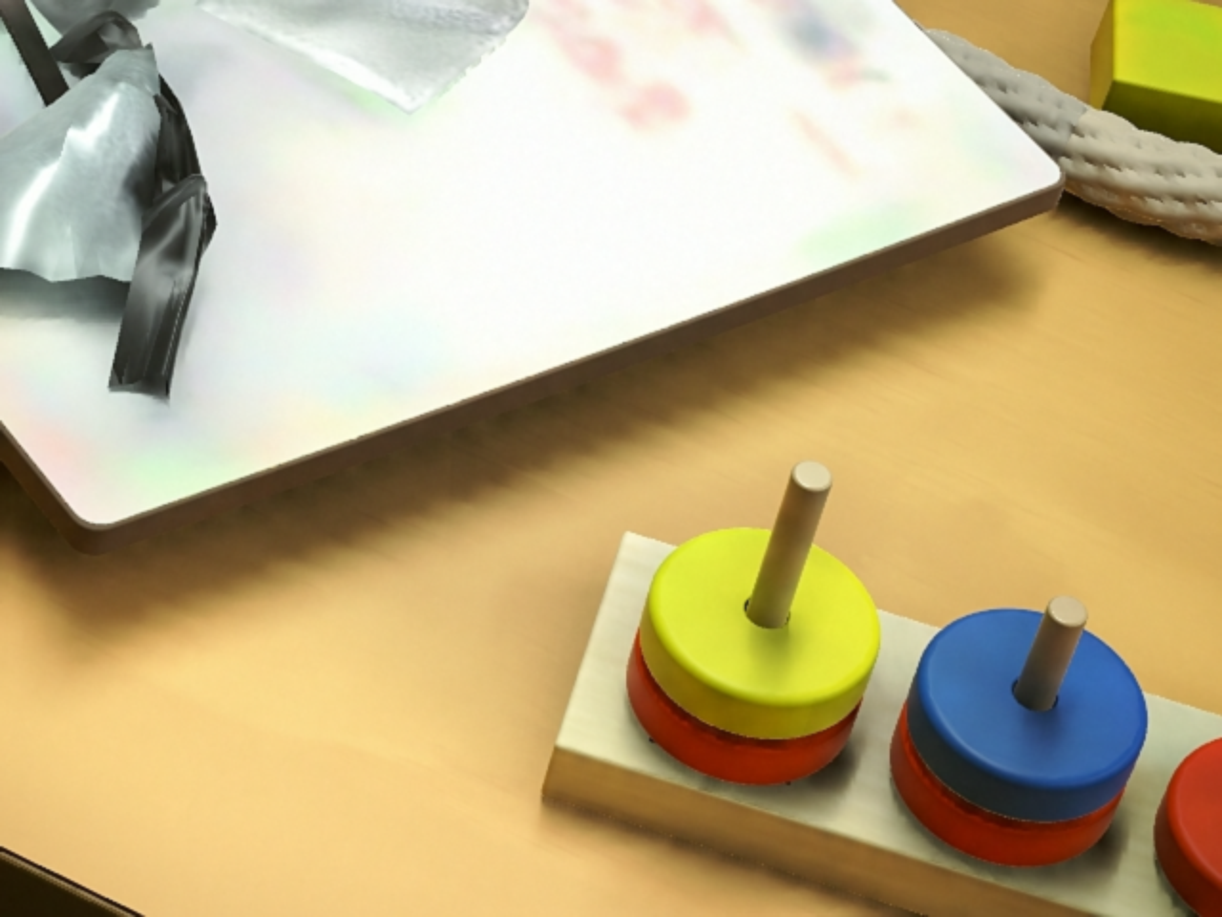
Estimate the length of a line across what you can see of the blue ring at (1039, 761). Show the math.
Real span ≈ 3.4 cm
Opposite edges: (916, 671), (1135, 761)
Span in the image = sqrt((1135 - 916)^2 + (761 - 671)^2) = 237 px
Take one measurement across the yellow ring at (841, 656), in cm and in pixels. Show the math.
Real span ≈ 3.5 cm
Opposite edges: (645, 598), (872, 670)
Span in the image = sqrt((872 - 645)^2 + (670 - 598)^2) = 238 px
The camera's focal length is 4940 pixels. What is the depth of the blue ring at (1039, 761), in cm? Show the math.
Depth = focal length * real span / span in the image = 4940 * 3.4 / 237 = 70.9 cm
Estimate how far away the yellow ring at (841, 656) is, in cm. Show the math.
Depth = focal length * real span / span in the image = 4940 * 3.5 / 238 = 72.6 cm
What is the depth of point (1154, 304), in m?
0.842
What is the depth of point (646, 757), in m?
0.729
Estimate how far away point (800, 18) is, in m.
0.843
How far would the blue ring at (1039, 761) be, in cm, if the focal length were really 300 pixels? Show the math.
Depth = focal length * real span / span in the image = 300 * 3.4 / 237 = 4.3 cm
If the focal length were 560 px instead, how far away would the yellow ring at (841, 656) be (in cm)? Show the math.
Depth = focal length * real span / span in the image = 560 * 3.5 / 238 = 8.2 cm
